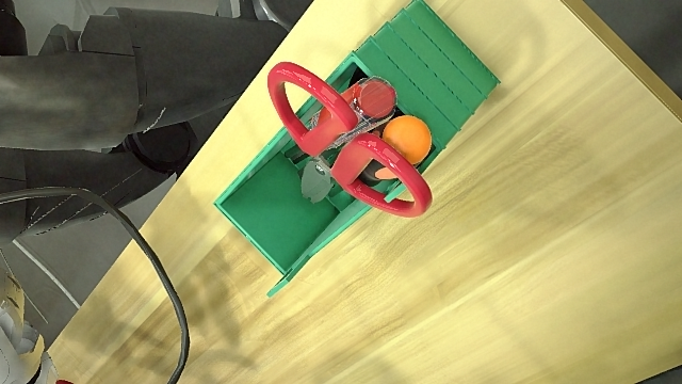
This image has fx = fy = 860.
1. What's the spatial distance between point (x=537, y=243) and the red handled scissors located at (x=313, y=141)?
Close to 157mm.
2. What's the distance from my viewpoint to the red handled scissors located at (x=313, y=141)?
I'd say 423mm.
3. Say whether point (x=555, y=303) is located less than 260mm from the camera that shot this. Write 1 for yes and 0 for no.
0
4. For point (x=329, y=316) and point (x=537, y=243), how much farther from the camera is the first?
About 138mm further away.
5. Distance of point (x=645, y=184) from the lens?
441mm or so.
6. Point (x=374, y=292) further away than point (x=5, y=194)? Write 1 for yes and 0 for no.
1
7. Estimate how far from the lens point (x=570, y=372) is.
Maybe 541mm.
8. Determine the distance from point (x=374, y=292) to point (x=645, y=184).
Looks like 217mm.
